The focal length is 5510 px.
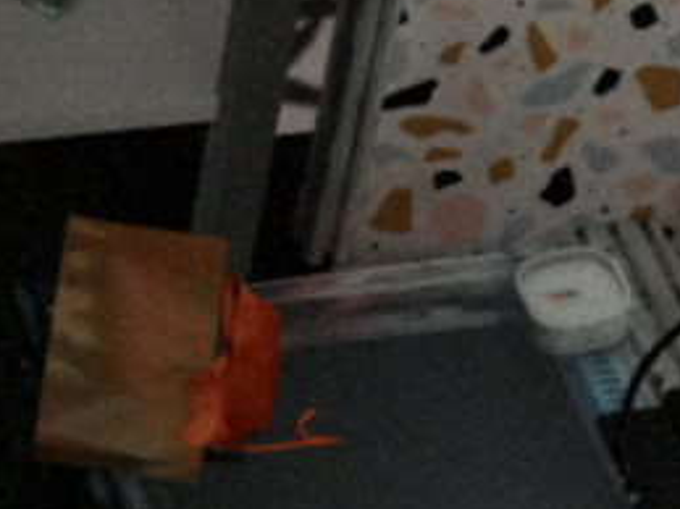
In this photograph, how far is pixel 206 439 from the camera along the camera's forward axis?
4.420m

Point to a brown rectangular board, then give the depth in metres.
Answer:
(101,350), 4.481 metres

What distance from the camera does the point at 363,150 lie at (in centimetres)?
454.4

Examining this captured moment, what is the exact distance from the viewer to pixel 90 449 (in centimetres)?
439.7

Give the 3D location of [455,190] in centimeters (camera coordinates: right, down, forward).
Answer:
(9.7, -5.4, 463.9)

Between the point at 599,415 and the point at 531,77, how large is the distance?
28.9 centimetres

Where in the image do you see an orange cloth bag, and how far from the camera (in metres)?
(248, 324), 4.549 metres

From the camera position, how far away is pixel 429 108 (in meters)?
4.562

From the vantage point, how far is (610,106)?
4.630m

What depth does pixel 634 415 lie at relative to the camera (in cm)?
454.0

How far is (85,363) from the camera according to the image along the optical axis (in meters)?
4.467

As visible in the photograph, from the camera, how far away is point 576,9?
453.9 centimetres

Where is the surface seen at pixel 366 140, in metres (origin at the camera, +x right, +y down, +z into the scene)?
(0.022, -0.094, 4.536)
